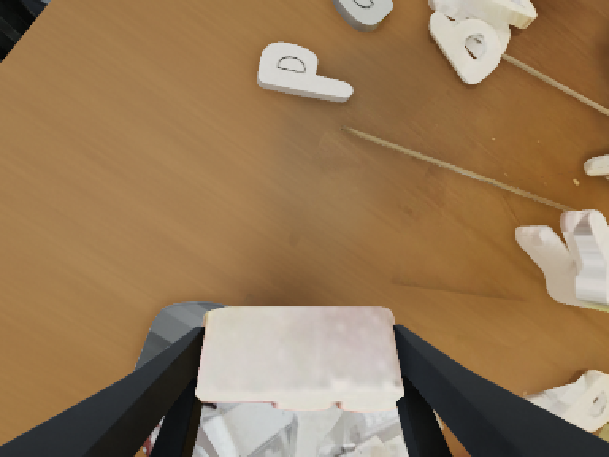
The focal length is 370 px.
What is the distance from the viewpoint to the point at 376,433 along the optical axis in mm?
220

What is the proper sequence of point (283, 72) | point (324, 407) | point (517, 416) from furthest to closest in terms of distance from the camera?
point (283, 72) → point (324, 407) → point (517, 416)

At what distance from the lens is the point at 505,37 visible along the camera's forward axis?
266 millimetres

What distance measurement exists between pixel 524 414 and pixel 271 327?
0.06 m

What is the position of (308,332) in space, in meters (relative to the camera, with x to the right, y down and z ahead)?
(0.001, 0.030, 0.106)

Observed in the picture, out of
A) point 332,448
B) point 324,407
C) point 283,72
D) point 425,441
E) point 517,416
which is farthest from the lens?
point 283,72

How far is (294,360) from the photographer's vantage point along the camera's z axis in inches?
3.97

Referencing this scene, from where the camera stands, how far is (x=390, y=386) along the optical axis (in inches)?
3.83

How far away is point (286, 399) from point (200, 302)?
5.60 inches

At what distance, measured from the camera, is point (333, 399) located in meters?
0.10

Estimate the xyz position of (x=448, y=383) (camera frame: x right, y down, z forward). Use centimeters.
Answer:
(2.8, 3.1, 7.3)

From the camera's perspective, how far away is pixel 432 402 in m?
0.08

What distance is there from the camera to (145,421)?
6.9cm

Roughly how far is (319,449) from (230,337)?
0.15m

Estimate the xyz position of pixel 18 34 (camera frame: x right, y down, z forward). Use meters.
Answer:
(-0.427, -0.290, 0.541)

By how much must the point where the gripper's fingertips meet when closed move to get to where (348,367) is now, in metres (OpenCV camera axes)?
(0.014, 0.003, -0.014)

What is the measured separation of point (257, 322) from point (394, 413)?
157mm

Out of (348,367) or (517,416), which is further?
(348,367)

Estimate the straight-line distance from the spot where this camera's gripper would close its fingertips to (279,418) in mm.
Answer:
131

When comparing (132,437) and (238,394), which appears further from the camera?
(238,394)

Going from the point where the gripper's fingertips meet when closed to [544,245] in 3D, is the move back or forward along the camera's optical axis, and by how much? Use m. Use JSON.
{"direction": "forward", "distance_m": 0.141}

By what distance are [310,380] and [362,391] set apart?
14 millimetres

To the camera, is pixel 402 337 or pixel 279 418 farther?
pixel 279 418

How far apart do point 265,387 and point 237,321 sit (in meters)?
0.02

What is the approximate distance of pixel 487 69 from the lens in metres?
0.26

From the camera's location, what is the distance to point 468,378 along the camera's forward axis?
74 mm

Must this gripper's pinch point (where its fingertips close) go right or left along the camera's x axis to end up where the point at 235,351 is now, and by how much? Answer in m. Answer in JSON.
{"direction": "left", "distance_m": 0.017}
